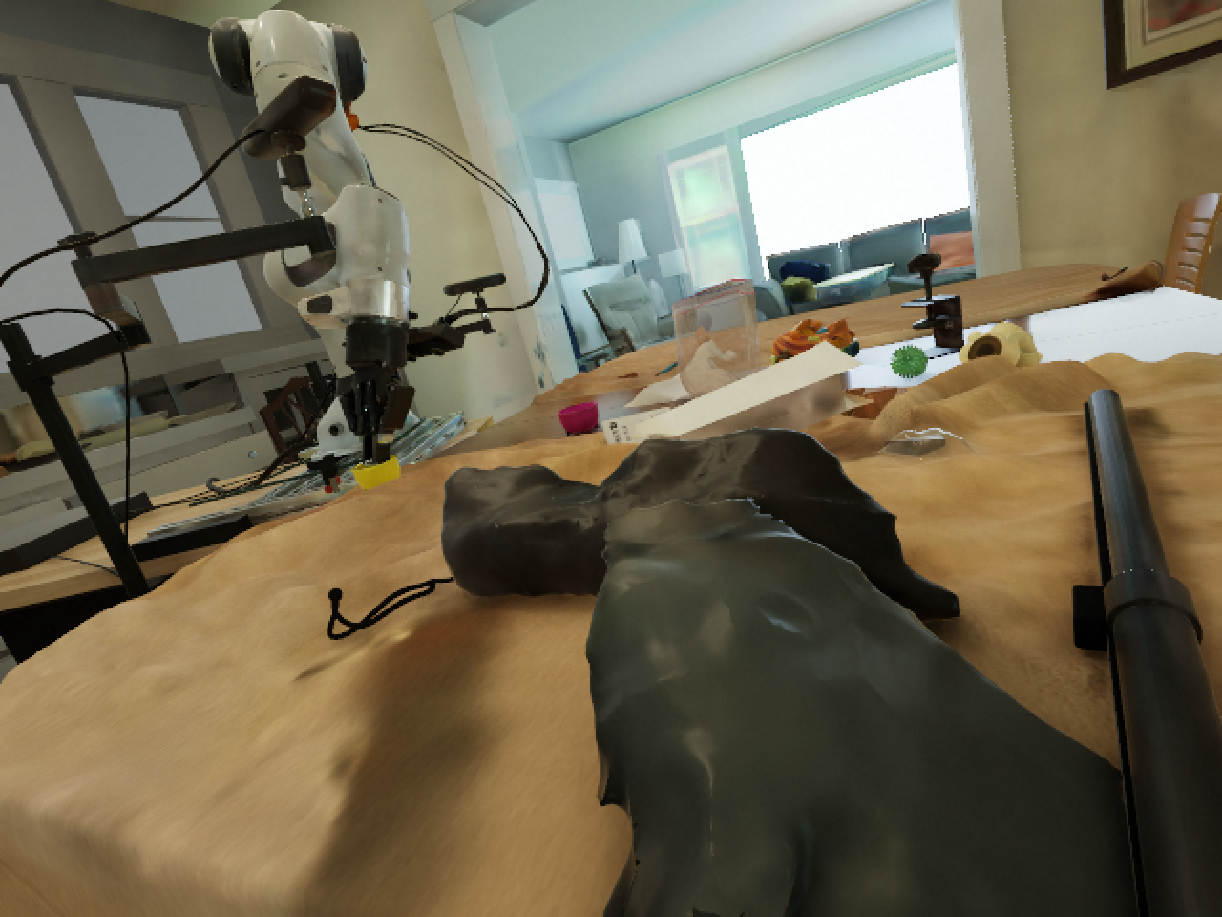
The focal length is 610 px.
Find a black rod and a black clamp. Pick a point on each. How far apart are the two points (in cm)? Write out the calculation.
Black rod: at (1146, 610), depth ≈ 21.2 cm
Black clamp: at (938, 308), depth ≈ 79.9 cm
Difference in the image plane ≈ 34.8 cm
Depth difference = 79.9 - 21.2 = 58.7 cm
Straight-line distance = √(difference in the image plane² + depth difference²) = √(34.8² + 58.7²) = 68.2 cm
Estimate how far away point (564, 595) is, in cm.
37.9
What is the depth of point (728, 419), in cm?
49.8
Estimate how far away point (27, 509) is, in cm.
180.9
